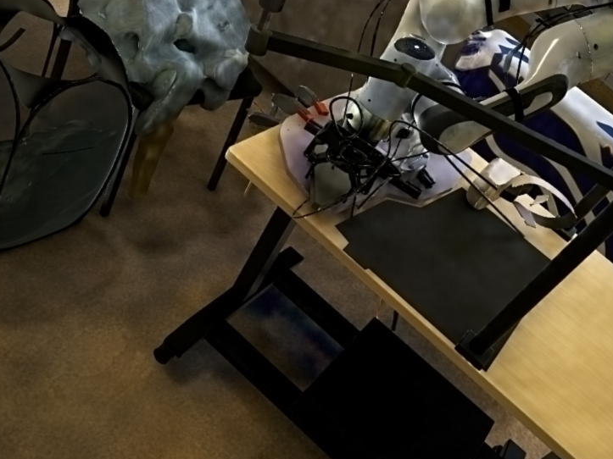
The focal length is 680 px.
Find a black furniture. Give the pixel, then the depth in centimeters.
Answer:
(242, 89), 204.4 centimeters

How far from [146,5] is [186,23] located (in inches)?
4.44

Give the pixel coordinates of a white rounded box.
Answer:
(493, 172)

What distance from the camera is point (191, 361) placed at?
1882 mm

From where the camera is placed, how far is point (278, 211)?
1741 mm

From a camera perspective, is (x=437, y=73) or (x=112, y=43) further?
(x=112, y=43)

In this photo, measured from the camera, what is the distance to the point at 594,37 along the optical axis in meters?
1.14

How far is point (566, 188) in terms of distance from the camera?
7.053 ft

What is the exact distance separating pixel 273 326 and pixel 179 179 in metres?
0.64

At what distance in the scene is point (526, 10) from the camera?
1.29 m

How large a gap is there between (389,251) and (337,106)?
17.61 inches

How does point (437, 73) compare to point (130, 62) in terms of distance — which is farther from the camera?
point (130, 62)

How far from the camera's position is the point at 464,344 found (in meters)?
1.23

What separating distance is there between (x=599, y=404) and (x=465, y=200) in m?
0.54

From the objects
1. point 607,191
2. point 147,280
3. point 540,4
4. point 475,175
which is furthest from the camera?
point 147,280

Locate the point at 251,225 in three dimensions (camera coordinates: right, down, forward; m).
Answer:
(-0.191, -0.013, 2.359)

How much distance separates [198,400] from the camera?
1.81m

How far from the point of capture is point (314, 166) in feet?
4.38

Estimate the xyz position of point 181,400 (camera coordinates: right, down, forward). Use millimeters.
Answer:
(-328, 451, 1786)
